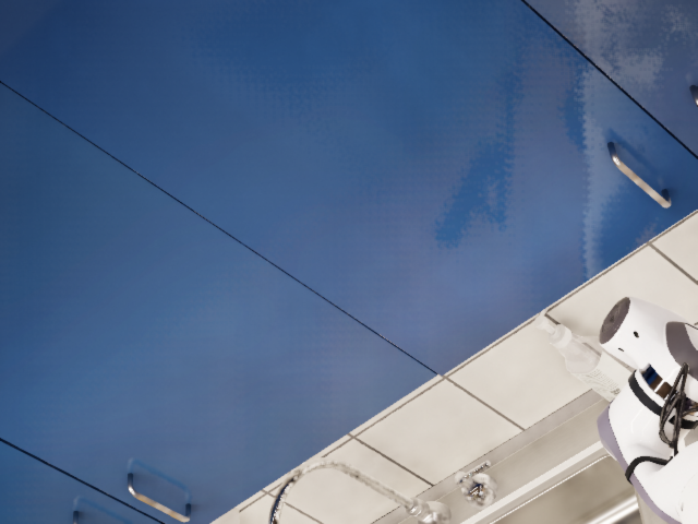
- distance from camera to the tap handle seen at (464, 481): 2.66 m
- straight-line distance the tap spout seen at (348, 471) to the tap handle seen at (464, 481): 0.19 m
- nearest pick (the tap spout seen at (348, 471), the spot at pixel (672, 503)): the spot at pixel (672, 503)
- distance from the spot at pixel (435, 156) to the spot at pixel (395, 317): 0.26 m
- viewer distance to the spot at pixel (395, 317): 1.95 m
